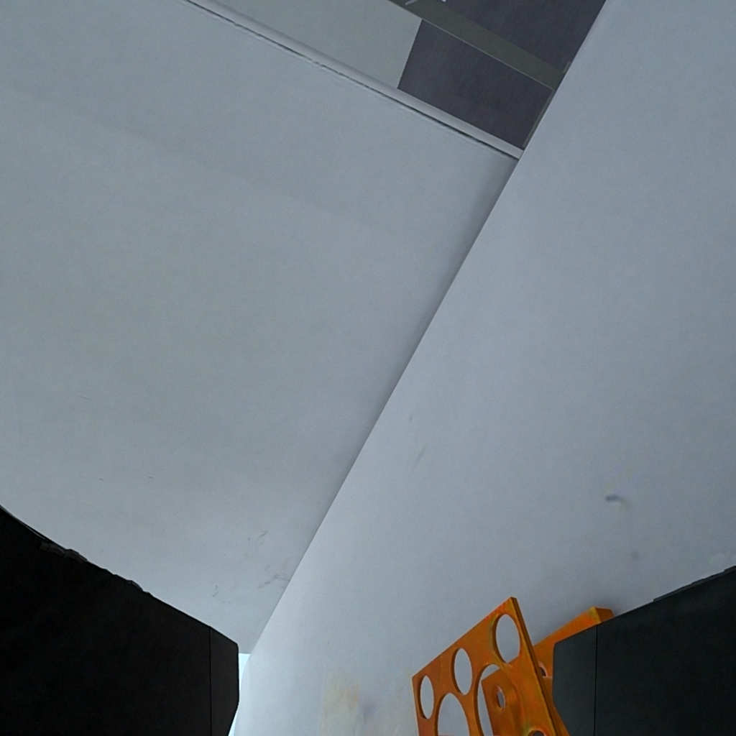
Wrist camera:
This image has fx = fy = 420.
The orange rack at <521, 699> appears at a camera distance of 0.158 meters.
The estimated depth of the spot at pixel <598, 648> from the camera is 0.064 meters.
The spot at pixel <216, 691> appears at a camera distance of 0.067 meters.
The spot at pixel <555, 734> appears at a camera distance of 0.141 meters.
